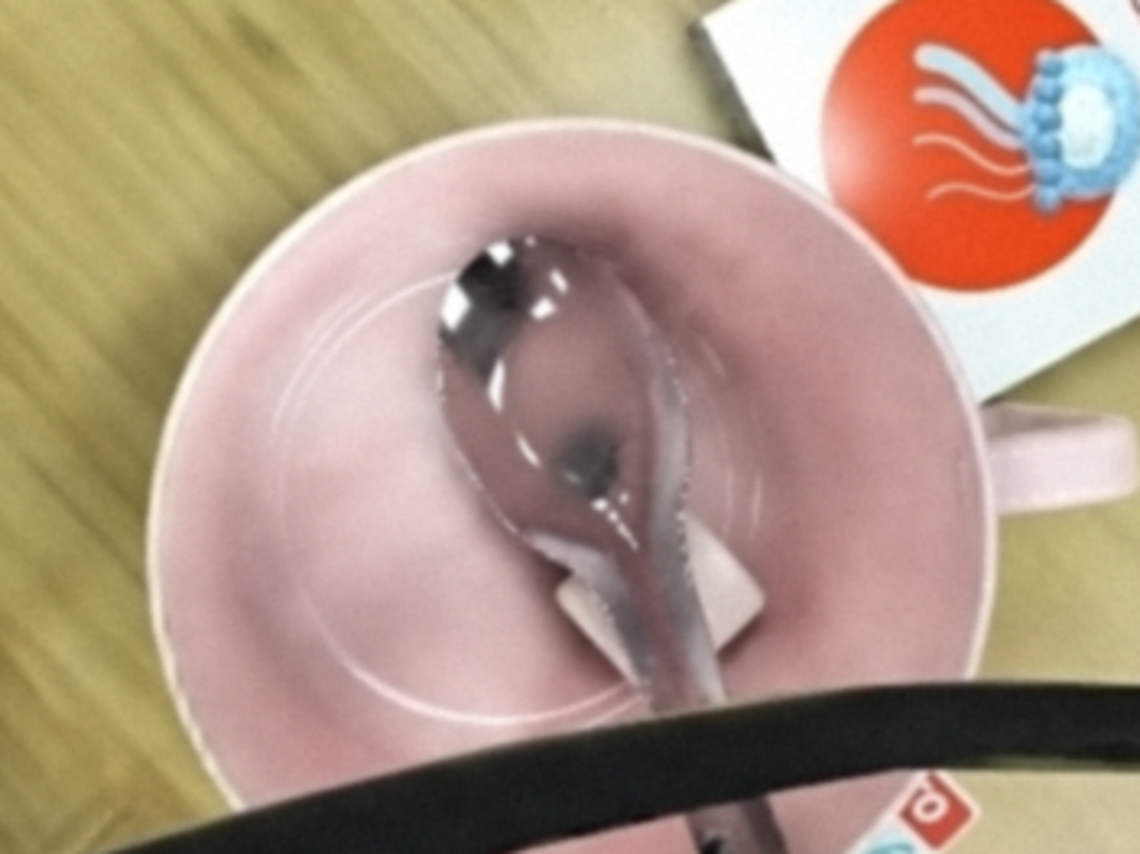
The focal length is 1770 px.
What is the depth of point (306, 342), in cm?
33.3
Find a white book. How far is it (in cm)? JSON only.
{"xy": [1027, 76], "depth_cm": 33.3}
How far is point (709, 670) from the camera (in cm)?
29.0
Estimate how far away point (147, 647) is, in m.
0.34
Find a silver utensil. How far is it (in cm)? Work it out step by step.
Position in the image: (586, 436)
Edges: (522, 237), (628, 662)
Size in pixels = sqrt((628 - 522)^2 + (662 - 237)^2) = 438 px
Actual size: about 8.2 cm
Depth = focal length * actual size / size in pixels = 1770 * 8.2 / 438 = 33.1 cm
